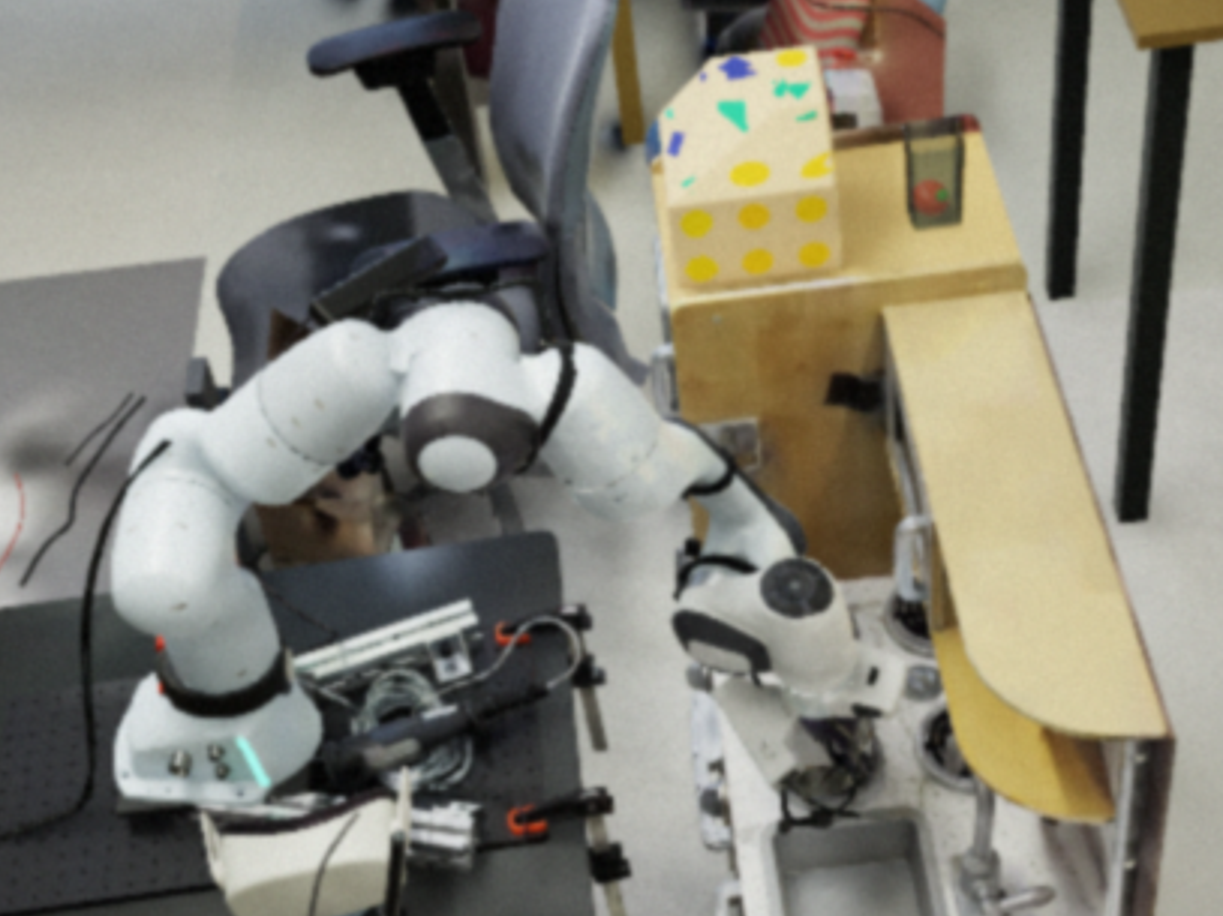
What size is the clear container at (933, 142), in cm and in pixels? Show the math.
Physical size ~ 11.8 cm
Opposite edges: (934, 117), (934, 227)
Size in the image = 227 - 117 = 110 px
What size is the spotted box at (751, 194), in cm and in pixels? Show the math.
Physical size ~ 24.5 cm
Opposite edges: (734, 54), (762, 278)
Size in the image = sqrt((762 - 734)**2 + (278 - 54)**2) = 226 px
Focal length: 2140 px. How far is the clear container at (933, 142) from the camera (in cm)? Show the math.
Depth = focal length * physical size / size in the image = 2140 * 11.8 / 110 = 229.6 cm
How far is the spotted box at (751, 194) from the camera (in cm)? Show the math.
Depth = focal length * physical size / size in the image = 2140 * 24.5 / 226 = 232.0 cm
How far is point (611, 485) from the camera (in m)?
1.943
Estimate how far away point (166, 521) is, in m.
1.978
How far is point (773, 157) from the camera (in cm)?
224.9
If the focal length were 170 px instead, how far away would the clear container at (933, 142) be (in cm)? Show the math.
Depth = focal length * physical size / size in the image = 170 * 11.8 / 110 = 18.2 cm
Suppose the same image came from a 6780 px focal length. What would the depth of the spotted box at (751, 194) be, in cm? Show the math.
Depth = focal length * physical size / size in the image = 6780 * 24.5 / 226 = 735.0 cm
